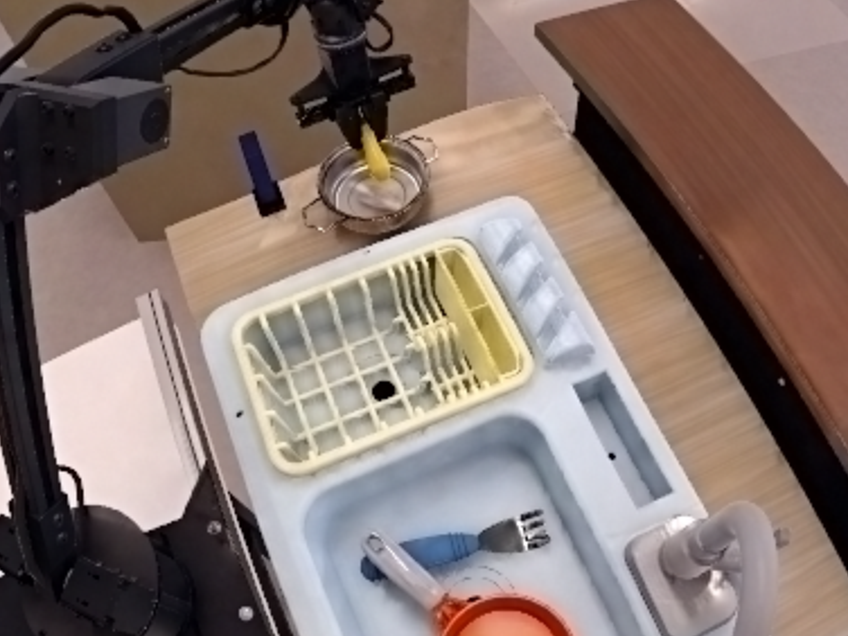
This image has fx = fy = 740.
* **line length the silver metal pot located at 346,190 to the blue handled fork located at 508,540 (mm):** 360
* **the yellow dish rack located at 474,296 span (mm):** 189
